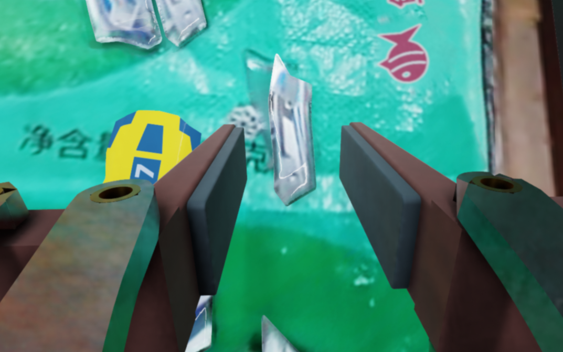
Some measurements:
(1) Would you say the spot at pixel (389, 203) sits under 10 centimeters away from the camera? Return a boolean.
Solution: true
(2) What depth does the camera see the spot at pixel (162, 10) at?
Solution: about 15.5 centimeters
(3) Guess how far the spot at pixel (459, 343) is from the lens.
Solution: about 4.6 centimeters
(4) How much extra depth does the spot at pixel (151, 181) have over the spot at pixel (236, 154)?
Solution: about 5.3 centimeters
